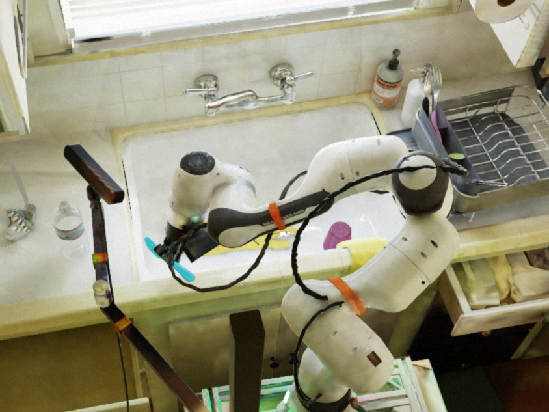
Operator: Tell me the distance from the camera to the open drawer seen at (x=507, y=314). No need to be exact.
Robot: Approximately 1.9 m.
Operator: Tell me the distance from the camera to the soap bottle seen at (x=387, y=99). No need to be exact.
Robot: Approximately 2.1 m.
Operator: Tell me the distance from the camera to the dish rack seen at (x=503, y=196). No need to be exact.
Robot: Approximately 1.9 m.
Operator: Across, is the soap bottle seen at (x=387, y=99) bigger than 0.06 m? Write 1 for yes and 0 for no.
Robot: 1
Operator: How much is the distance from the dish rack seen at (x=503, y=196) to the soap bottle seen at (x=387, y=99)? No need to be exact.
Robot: Approximately 0.5 m.
